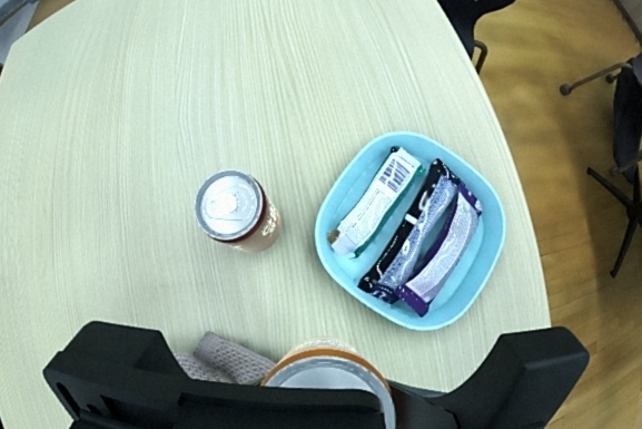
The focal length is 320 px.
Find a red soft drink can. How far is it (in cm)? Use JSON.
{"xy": [242, 201], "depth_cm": 22.9}
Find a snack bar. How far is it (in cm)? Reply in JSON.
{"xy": [405, 259], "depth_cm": 29.8}
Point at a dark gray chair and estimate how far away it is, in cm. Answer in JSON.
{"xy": [455, 12], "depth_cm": 66.5}
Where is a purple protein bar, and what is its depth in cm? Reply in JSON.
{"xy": [444, 245], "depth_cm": 29.7}
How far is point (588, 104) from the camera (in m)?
1.129
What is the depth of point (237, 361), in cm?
29.0
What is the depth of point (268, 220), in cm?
25.2
